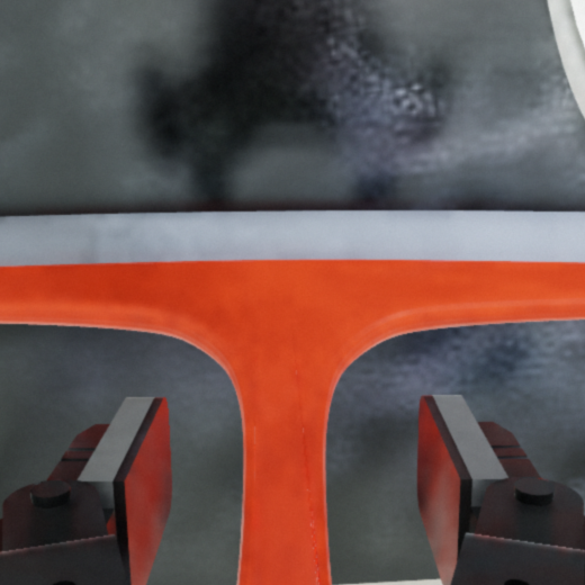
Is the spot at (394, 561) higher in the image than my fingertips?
No.
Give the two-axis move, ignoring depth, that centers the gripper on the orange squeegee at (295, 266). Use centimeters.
The lateral and vertical move bringing the gripper in line with the orange squeegee is 0.0cm right and 2.3cm up.
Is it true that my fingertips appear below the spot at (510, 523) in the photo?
No.
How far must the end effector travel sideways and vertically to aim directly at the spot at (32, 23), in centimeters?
Getting the TCP in line with the spot at (32, 23) takes 6.0cm left and 7.6cm up.
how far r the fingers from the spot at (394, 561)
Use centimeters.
From the end effector fingertips to the spot at (394, 561) it is 12.8cm.
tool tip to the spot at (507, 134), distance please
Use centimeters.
Measured at the fingertips, my distance to the spot at (507, 134) is 10.4cm.
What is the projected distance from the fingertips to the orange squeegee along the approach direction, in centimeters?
The approach depth from the fingertips to the orange squeegee is about 5.6cm.
